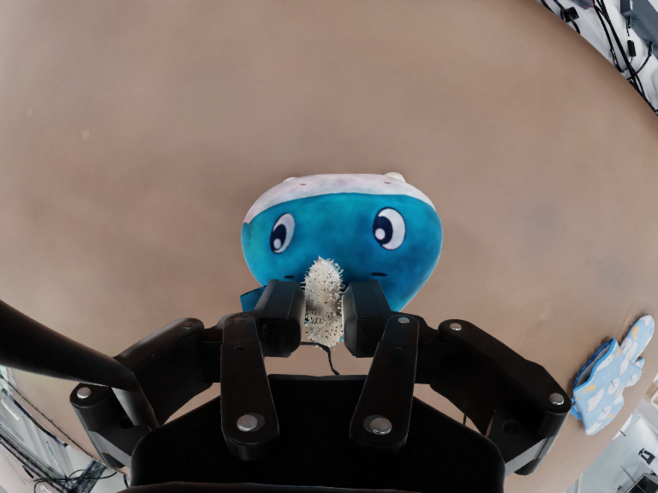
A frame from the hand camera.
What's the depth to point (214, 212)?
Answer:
About 33.7 centimeters.
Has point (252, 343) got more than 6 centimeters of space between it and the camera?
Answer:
Yes
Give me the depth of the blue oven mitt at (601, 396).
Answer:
37.2 centimeters from the camera.
